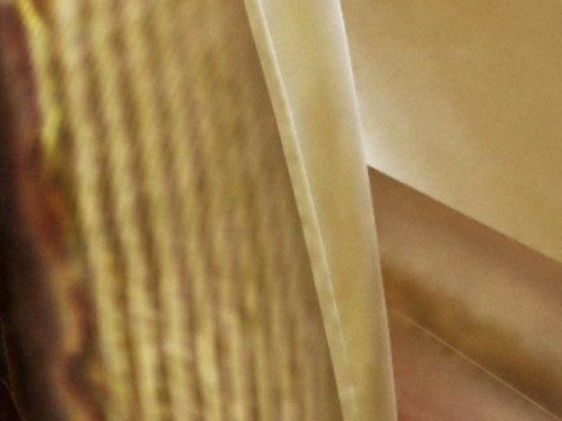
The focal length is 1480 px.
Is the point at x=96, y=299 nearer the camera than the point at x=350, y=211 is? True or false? false
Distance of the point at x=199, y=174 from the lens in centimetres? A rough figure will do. approximately 15 cm
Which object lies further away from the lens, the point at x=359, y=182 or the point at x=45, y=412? the point at x=45, y=412
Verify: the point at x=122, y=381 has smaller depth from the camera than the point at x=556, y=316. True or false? true
